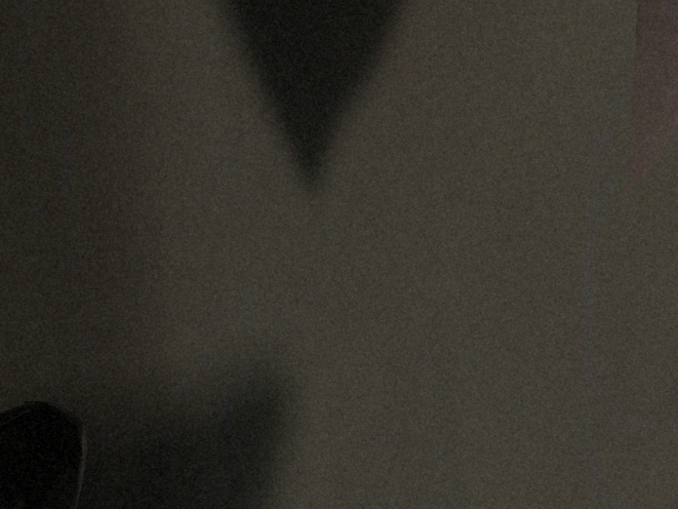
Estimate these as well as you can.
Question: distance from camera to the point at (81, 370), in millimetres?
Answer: 161

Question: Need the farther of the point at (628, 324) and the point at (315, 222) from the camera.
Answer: point at (628, 324)

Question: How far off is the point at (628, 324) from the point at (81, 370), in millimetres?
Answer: 181

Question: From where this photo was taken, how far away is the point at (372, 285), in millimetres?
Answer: 197

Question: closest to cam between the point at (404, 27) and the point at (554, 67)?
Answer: point at (404, 27)

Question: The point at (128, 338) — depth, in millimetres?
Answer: 160

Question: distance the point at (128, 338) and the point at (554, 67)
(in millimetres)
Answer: 140

